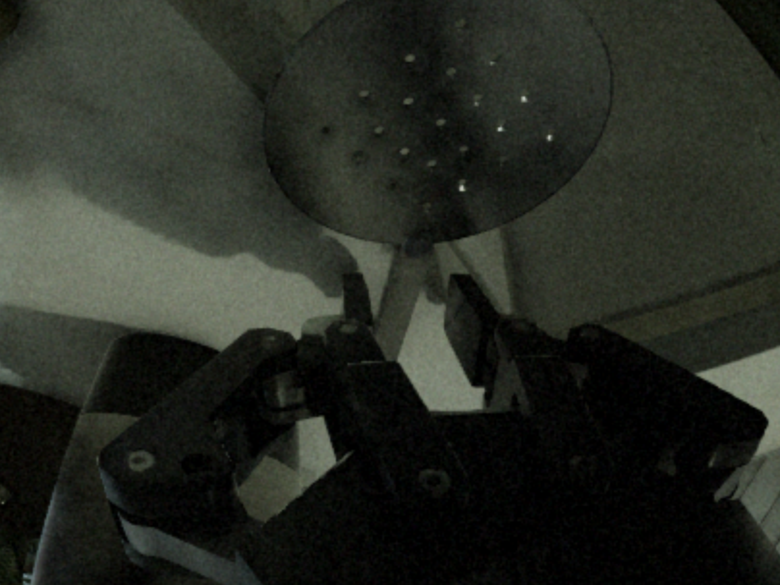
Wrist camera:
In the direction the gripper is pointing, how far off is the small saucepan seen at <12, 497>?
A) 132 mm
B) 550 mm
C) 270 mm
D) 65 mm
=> D
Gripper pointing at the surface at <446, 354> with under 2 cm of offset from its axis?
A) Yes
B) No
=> B
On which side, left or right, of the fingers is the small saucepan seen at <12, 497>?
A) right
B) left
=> B
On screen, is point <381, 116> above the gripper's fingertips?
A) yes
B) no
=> A
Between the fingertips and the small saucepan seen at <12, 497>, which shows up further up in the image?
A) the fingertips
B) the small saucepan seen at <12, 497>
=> A
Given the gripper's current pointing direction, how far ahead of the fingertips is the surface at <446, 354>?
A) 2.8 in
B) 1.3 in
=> B
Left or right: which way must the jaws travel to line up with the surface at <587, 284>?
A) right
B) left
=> A
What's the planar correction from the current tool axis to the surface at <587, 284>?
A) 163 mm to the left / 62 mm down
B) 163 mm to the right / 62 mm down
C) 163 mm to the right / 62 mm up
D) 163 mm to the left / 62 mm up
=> B
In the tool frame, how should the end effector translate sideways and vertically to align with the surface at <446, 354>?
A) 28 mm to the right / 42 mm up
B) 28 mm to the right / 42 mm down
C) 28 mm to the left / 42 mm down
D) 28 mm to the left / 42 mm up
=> B
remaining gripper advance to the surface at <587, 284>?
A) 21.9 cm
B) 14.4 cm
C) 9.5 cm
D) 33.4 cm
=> B
